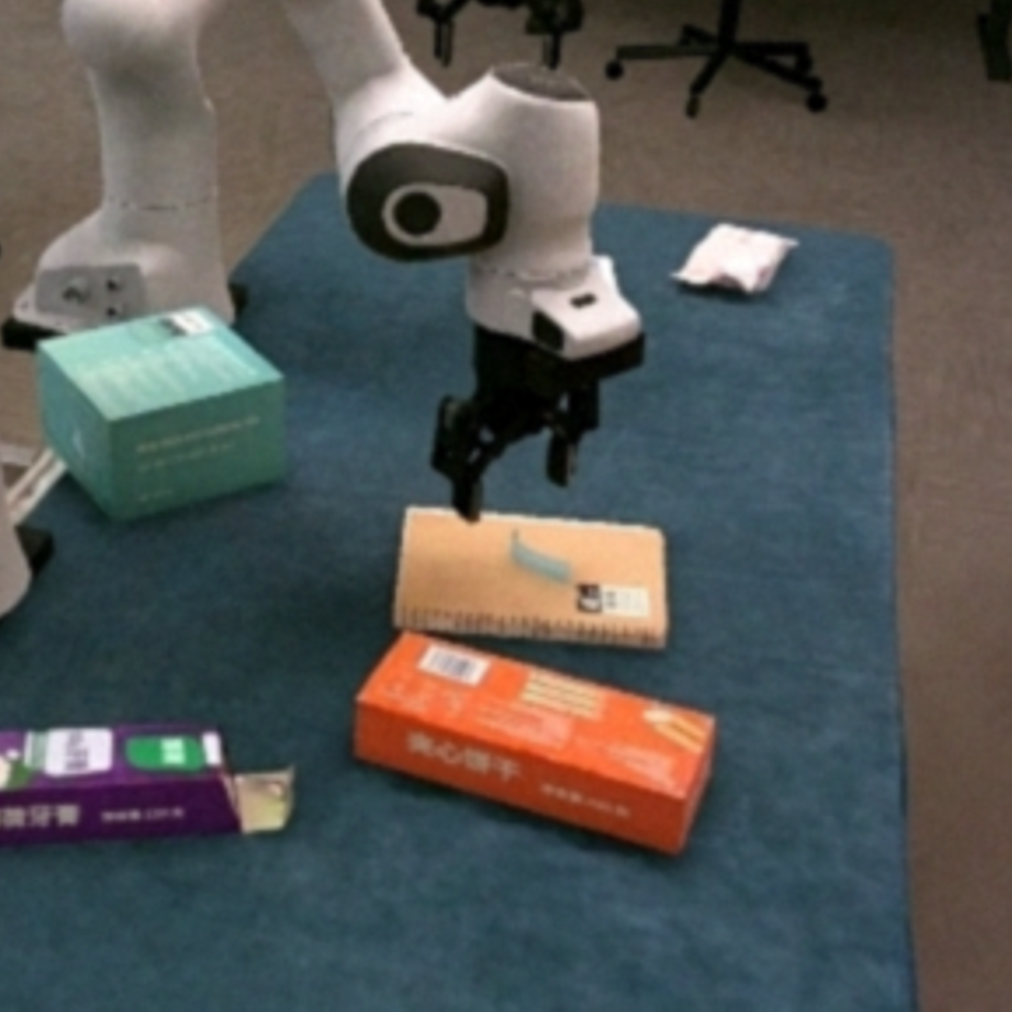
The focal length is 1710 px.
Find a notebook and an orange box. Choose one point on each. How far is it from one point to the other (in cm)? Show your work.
Notebook: pixel (614, 604), depth ≈ 133.1 cm
Orange box: pixel (411, 726), depth ≈ 114.5 cm
Gap across the image ≈ 17.1 cm
Depth gap = 133.1 - 114.5 = 18.6 cm
Straight-line distance = sqrt(gap across the image^2 + depth gap^2) = sqrt(17.1^2 + 18.6^2) = 25.3 cm
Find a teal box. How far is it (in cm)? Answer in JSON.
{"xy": [194, 397], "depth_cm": 142.0}
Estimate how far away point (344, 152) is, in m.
1.195
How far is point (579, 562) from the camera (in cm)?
138.2
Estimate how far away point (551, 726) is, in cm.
113.8
